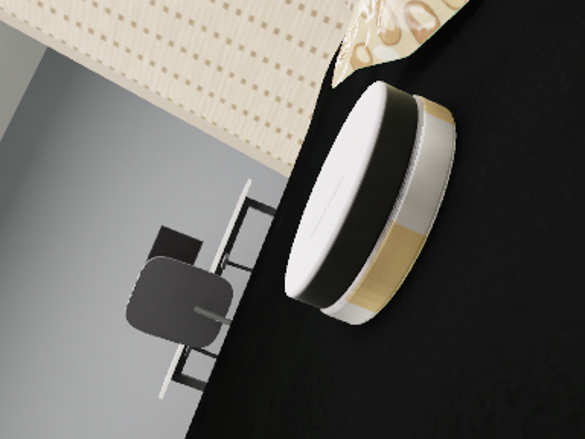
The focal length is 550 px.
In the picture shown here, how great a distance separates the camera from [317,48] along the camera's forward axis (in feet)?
3.243

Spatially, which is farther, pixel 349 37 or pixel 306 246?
pixel 349 37

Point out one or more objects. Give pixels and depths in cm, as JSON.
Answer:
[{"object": "round tin", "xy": [409, 238], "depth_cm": 14.4}]

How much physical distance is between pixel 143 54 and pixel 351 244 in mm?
990

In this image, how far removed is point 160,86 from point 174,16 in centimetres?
14.2

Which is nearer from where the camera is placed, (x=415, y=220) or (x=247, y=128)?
(x=415, y=220)

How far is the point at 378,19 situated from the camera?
0.756 ft

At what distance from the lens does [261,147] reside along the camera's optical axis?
1.113 metres

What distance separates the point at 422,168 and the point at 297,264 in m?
0.054

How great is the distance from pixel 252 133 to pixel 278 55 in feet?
0.548

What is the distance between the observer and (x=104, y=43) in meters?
1.039

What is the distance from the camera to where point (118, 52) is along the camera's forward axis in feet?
3.431

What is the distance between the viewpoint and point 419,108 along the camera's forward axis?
0.522ft

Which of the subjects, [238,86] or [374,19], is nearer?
[374,19]

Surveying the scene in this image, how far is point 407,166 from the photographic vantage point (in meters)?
0.146

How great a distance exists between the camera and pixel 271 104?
1059mm

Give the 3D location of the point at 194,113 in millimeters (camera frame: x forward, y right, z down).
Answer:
(1094, -193, -208)

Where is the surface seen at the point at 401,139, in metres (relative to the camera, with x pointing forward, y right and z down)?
(0.147, 0.029, -0.021)
